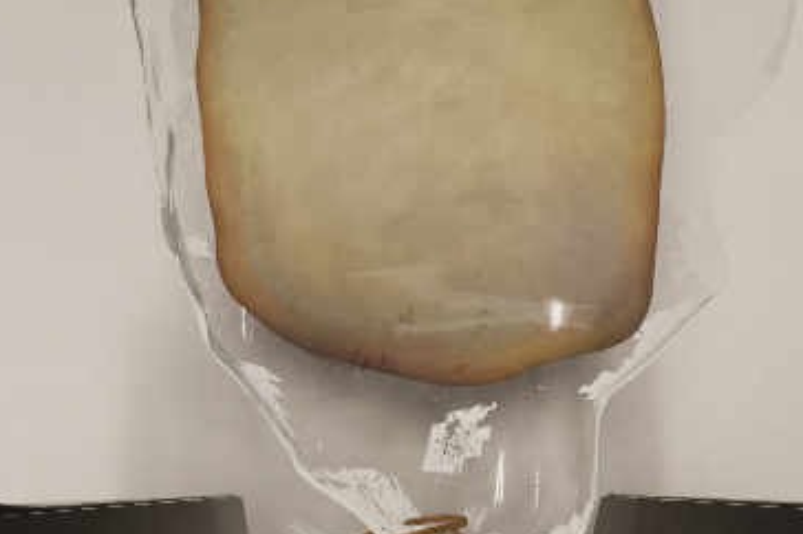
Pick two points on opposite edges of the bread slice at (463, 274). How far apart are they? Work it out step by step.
True span ≈ 11.1 cm
Endpoints: (181, 274), (727, 274)
Apparent span = 727 − 181 = 546 px
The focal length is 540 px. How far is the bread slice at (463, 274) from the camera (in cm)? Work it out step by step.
Depth = focal length × true span ÷ apparent span = 540 × 11.1 ÷ 546 = 11.0 cm
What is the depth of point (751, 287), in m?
0.132
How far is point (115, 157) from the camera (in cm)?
14.7
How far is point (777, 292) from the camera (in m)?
0.131
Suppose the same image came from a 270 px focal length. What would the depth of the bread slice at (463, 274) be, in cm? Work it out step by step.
Depth = focal length × true span ÷ apparent span = 270 × 11.1 ÷ 546 = 5.5 cm
